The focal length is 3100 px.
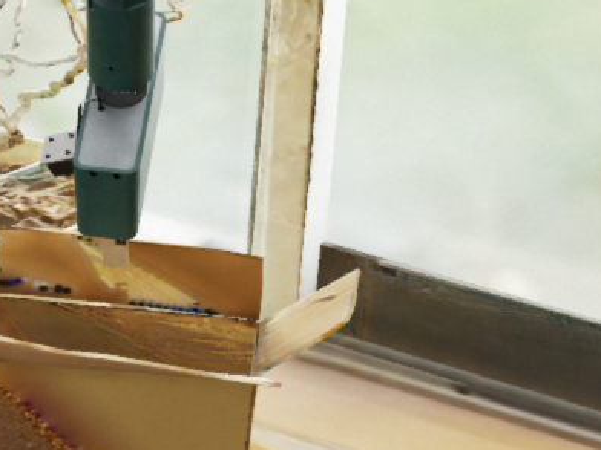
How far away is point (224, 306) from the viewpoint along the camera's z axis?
7.631 ft

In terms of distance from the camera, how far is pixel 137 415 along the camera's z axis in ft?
7.439

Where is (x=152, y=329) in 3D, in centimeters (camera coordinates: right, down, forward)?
(-11.2, 7.9, 233.5)

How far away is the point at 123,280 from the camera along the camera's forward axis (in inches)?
91.19

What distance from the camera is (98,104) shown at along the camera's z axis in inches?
83.81

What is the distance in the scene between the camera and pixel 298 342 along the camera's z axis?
2.248 m

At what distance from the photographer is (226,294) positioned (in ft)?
7.593

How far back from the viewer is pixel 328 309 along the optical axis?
226.7 cm

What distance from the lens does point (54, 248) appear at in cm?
229.5

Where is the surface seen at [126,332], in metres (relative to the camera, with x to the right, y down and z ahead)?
(-0.131, 0.082, 2.337)

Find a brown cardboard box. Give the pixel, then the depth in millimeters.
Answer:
[149, 435], 2274 millimeters
